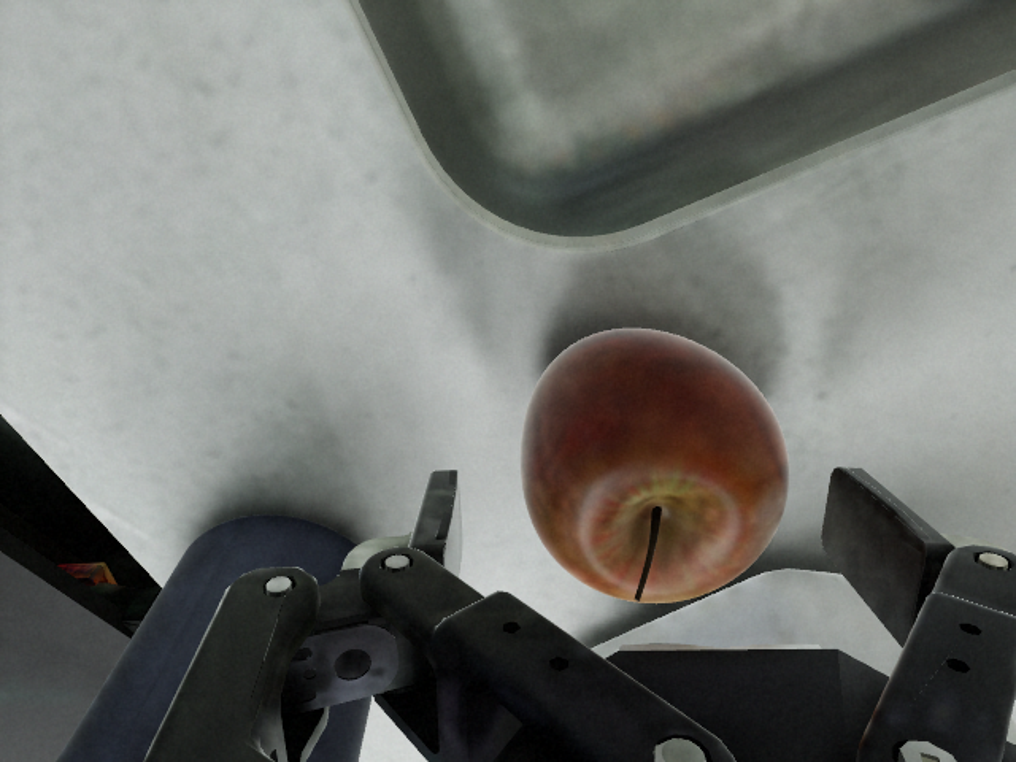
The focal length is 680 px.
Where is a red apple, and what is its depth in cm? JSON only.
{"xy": [605, 438], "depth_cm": 14.1}
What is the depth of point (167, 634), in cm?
17.5
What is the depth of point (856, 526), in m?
0.144
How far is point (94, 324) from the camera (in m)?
0.187
